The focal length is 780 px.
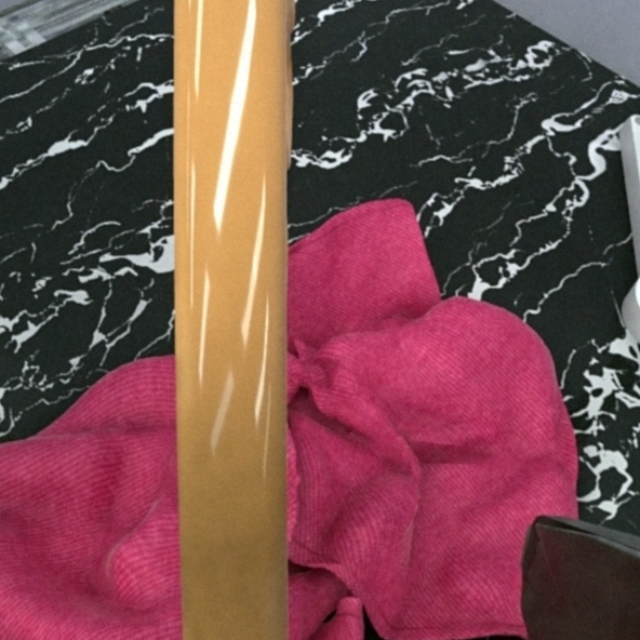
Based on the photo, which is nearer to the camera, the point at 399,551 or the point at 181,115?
the point at 181,115

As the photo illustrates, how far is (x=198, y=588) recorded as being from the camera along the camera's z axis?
93mm

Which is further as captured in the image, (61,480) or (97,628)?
(61,480)

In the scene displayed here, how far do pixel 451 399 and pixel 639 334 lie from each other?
157 mm

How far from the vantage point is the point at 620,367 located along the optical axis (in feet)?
1.616

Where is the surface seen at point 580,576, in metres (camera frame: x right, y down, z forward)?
(0.026, 0.026, 0.079)

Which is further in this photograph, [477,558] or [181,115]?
[477,558]

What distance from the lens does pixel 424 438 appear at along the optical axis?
0.422 metres

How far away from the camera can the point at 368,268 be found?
47.8cm

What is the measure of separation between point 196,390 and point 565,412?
0.396 metres

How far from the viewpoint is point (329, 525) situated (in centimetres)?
38.2

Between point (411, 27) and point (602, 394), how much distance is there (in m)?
0.375

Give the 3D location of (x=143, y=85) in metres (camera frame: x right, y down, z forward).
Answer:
(-0.138, -0.183, 0.608)

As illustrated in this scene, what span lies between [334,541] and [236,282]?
302 mm

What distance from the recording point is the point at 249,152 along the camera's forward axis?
0.088 metres

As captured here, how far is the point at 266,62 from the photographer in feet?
0.292

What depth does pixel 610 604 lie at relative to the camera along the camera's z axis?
72 mm
